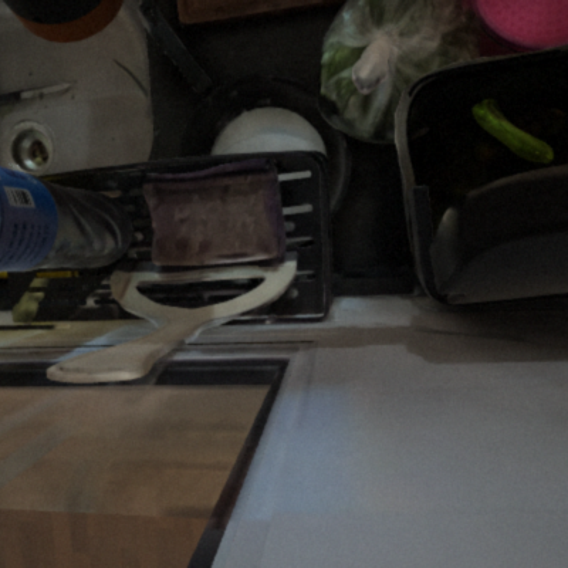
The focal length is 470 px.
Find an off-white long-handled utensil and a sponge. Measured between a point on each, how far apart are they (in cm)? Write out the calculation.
Off-white long-handled utensil: at (176, 324), depth ≈ 34.9 cm
Sponge: at (246, 208), depth ≈ 37.6 cm
Difference across the image ≈ 10.5 cm
Depth difference = 37.6 - 34.9 = 2.7 cm
Distance = sqrt(difference across the image^2 + depth difference^2) = sqrt(10.5^2 + 2.7^2) = 10.8 cm
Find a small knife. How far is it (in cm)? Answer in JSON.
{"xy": [26, 94], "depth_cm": 78.7}
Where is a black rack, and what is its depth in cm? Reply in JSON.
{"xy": [318, 291], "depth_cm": 39.5}
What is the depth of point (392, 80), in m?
0.451
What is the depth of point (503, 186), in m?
0.208
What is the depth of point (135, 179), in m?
0.416
